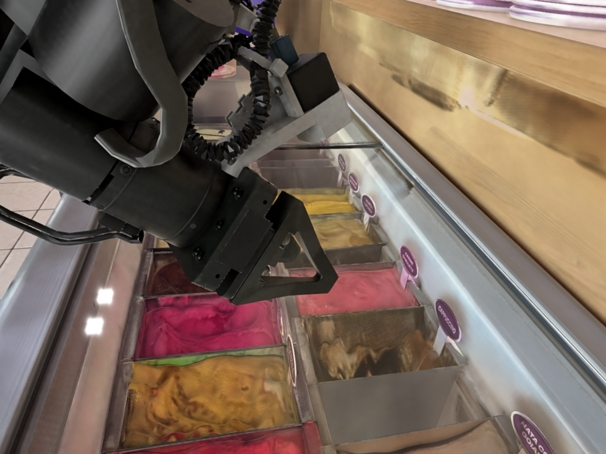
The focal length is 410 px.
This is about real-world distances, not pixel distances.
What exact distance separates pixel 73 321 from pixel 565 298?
1.800ft

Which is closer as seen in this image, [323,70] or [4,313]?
[323,70]

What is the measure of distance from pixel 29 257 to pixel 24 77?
0.390 meters

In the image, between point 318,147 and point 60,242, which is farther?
point 318,147

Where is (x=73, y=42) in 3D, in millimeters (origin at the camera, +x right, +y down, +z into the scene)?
(-83, -66, 149)

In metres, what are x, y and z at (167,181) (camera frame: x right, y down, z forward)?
(-0.068, -0.023, 0.207)

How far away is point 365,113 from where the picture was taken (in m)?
1.035

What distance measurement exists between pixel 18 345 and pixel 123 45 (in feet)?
1.134

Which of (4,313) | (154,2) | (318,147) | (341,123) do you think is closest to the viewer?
(154,2)

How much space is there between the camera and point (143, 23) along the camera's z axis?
132 mm

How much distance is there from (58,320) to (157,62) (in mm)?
364

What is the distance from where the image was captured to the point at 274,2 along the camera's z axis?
0.701ft

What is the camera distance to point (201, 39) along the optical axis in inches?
6.14

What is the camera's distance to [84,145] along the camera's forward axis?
0.184 metres

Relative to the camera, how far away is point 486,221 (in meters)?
0.621

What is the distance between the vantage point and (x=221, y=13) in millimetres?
164

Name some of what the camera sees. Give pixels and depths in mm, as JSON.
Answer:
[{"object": "display freezer", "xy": [574, 322], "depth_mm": 447}]

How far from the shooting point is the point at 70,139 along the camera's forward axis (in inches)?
7.14
